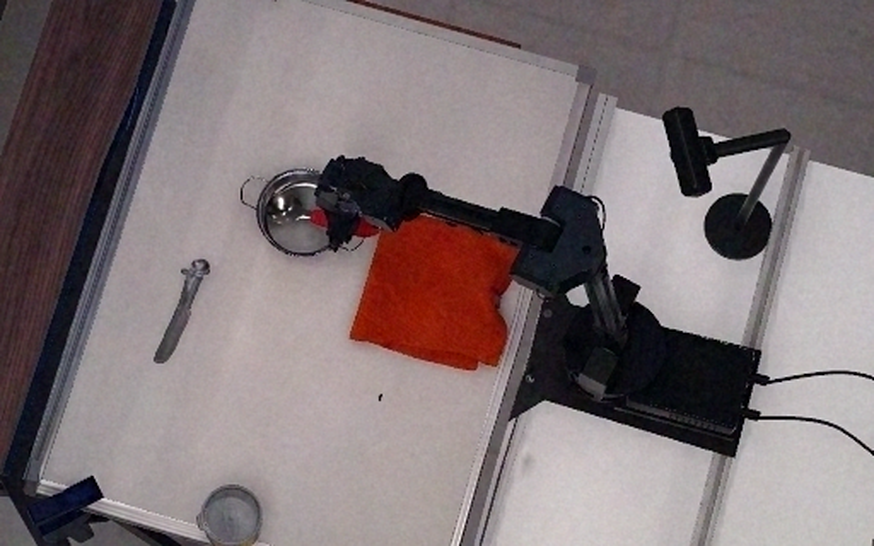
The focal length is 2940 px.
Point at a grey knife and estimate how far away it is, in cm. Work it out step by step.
Location: (193, 272)
Edges: (155, 363), (200, 259)
Size in the image = √((200 − 155)² + (363 − 259)²) = 113 px
True size ≈ 12.5 cm
Distance = focal length × true size / size in the image = 2940 × 12.5 / 113 = 325.2 cm
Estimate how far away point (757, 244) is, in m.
3.270
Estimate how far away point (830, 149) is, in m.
4.054
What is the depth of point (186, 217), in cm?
323.2
